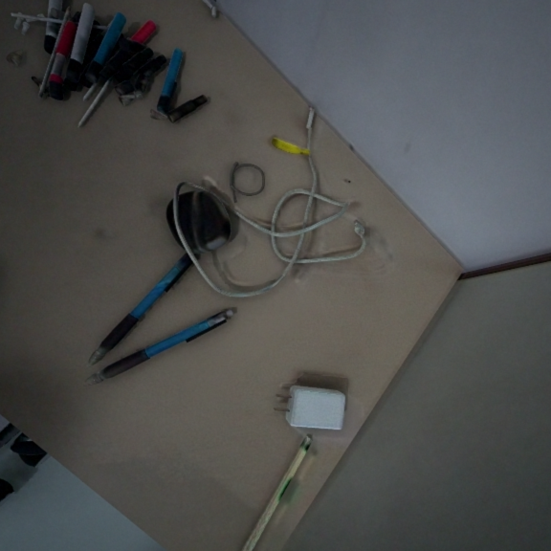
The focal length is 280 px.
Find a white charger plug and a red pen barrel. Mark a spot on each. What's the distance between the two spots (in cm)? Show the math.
White charger plug: at (312, 411), depth ≈ 28.4 cm
Red pen barrel: at (57, 68), depth ≈ 28.2 cm
Offset in the image plane ≈ 42.9 cm
Depth offset = 28.4 - 28.2 = 0.2 cm
Distance = sqrt(offset in the image plane^2 + depth offset^2) = sqrt(42.9^2 + 0.2^2) = 42.9 cm
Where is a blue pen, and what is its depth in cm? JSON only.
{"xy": [148, 301], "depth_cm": 27.1}
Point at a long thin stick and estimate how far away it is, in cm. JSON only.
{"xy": [253, 541], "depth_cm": 26.3}
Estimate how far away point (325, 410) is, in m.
0.288
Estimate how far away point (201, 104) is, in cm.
33.0
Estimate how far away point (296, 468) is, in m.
0.286
